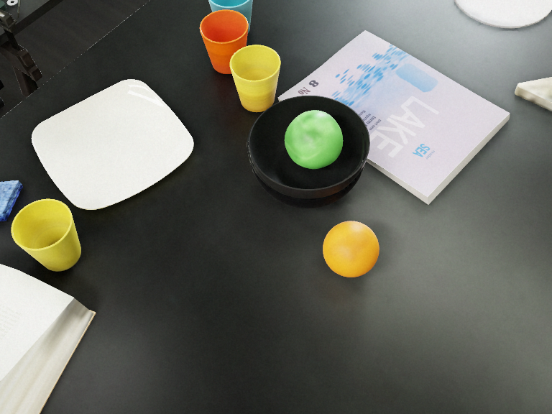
- the booklet at (x=412, y=127) → the white plate at (x=113, y=128) length: 468 millimeters
- Euclidean the orange ball at (x=347, y=241)–the yellow cup at (x=51, y=226): 407 millimeters
- line length the green ball at (x=312, y=132) to the orange cup at (x=223, y=37): 324 millimeters
- distance from camera to the green ball at (x=312, y=132): 850 millimeters
- the orange ball at (x=347, y=241) camera range: 810 millimeters
- the spot at pixel (x=8, y=412) to the spot at pixel (x=408, y=342) dist: 488 millimeters
- nearest pick (the booklet at (x=412, y=127), the spot at pixel (x=90, y=29)): the booklet at (x=412, y=127)
